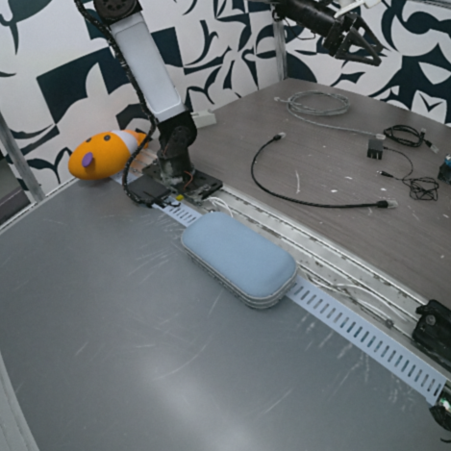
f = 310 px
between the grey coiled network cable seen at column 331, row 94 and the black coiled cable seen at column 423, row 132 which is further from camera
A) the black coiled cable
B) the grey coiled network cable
B) the grey coiled network cable

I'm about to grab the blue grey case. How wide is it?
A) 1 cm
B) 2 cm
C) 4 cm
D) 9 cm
D) 9 cm

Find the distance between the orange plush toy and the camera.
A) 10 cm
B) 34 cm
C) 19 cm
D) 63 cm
D) 63 cm

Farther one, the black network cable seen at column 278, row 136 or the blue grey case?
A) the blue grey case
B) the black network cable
B) the black network cable

